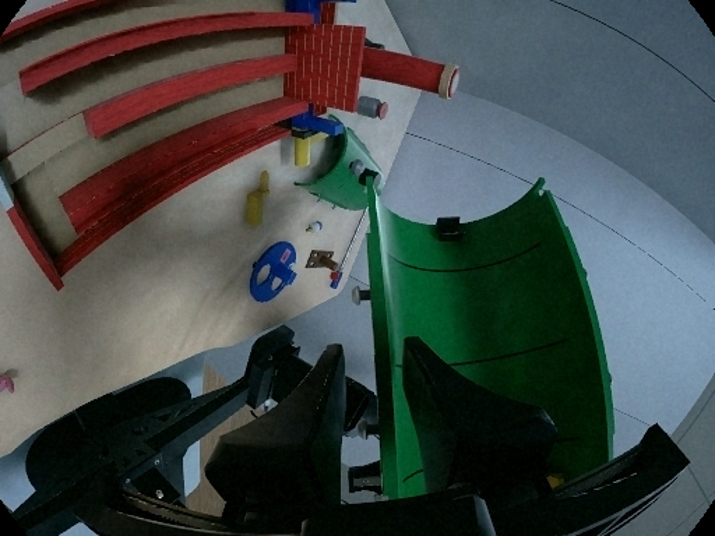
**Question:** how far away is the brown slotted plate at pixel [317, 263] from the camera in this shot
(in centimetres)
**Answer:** It's roughly 56 centimeters from the lens.

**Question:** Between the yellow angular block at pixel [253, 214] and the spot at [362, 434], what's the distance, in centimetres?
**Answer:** 28 centimeters or so.

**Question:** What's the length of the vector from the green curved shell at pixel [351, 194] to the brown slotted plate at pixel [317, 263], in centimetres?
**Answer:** Somewhere around 17 centimeters.

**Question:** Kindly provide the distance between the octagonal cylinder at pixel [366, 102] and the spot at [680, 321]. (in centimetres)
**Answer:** Looks like 97 centimeters.

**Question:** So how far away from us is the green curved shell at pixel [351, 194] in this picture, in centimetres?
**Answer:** Around 46 centimeters.

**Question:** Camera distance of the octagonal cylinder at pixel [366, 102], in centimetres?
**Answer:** Somewhere near 41 centimeters.

